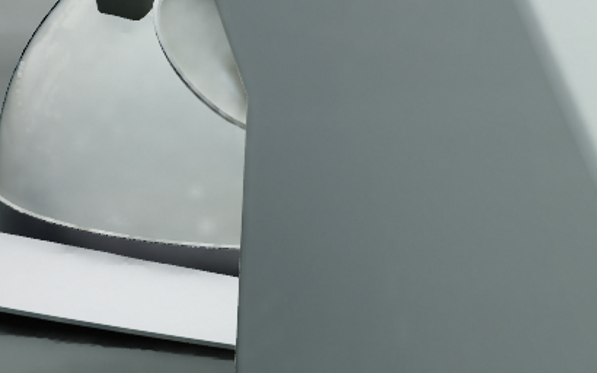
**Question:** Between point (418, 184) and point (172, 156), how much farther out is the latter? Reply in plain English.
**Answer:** 137 millimetres more distance.

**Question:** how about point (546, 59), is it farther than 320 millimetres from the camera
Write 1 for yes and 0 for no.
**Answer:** 1

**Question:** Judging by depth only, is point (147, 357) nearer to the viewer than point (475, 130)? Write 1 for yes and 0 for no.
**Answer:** 0

